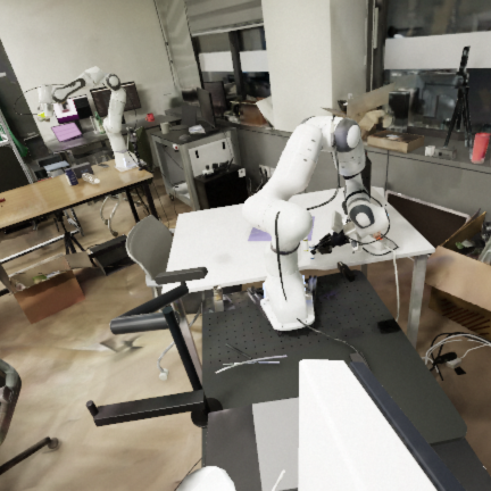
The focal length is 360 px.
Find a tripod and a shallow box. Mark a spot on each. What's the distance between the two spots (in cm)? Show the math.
Tripod: pixel (460, 106), depth ≈ 224.1 cm
Shallow box: pixel (409, 141), depth ≈ 246.9 cm
Difference in the image plane ≈ 26.8 cm
Depth difference = 246.9 - 224.1 = 22.8 cm
Straight-line distance = √(difference in the image plane² + depth difference²) = √(26.8² + 22.8²) = 35.2 cm
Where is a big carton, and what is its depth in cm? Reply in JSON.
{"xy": [485, 283], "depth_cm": 171.5}
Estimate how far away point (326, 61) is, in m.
2.72
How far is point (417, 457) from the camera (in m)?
0.23
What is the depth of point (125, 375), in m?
2.16
